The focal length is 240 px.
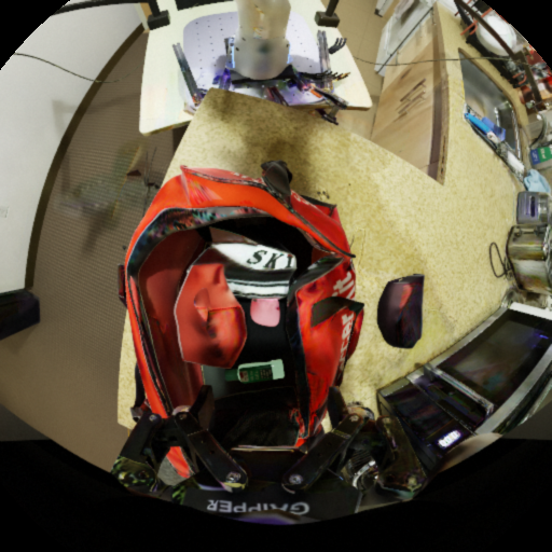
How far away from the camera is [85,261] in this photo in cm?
117.9

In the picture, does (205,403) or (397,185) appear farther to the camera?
(397,185)

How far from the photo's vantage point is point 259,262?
287mm

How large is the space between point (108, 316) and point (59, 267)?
1.752 feet

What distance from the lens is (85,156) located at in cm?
110.2

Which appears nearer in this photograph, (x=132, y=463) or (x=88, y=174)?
(x=132, y=463)

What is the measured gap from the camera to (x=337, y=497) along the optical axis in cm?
6.4

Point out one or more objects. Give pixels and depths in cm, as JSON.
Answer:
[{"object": "dark rounded block", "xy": [405, 294], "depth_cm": 41.7}, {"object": "bottle", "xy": [268, 369], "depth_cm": 42.9}, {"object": "pink rounded block", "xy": [263, 317], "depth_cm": 34.6}, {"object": "blue utensil", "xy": [490, 134], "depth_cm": 43.6}]

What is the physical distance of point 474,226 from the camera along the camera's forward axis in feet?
1.600

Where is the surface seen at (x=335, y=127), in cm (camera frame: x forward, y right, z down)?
(42.7, 12.7, -31.6)

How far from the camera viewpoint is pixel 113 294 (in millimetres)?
1222

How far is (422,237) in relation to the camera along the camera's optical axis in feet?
1.542

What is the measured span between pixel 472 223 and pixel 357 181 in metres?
0.381

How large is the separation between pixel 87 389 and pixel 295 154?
2.008 metres

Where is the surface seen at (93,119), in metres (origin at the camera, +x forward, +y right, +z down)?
(1.070, -1.307, -1.122)

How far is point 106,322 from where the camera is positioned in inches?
48.43

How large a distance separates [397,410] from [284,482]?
447 millimetres

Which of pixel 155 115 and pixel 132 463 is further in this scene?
pixel 155 115
